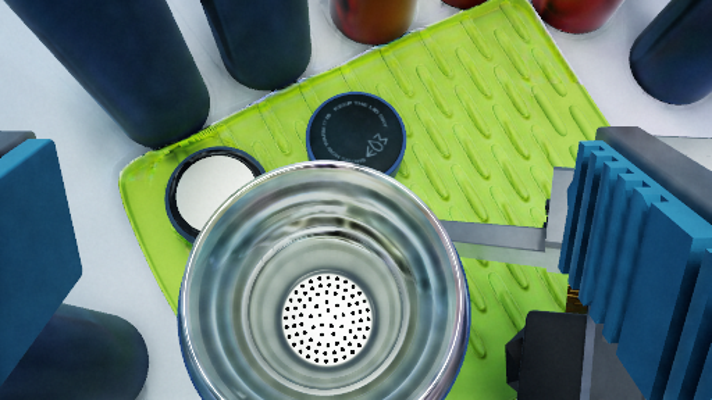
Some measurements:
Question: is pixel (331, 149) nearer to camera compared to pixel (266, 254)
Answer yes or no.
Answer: no

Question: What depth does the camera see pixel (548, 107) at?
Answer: 405 mm

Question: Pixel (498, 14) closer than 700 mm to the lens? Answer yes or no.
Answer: yes

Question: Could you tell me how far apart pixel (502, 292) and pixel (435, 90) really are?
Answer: 143 mm

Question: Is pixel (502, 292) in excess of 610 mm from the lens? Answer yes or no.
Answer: no

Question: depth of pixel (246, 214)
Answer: 121 mm

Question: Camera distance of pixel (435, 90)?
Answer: 406 mm

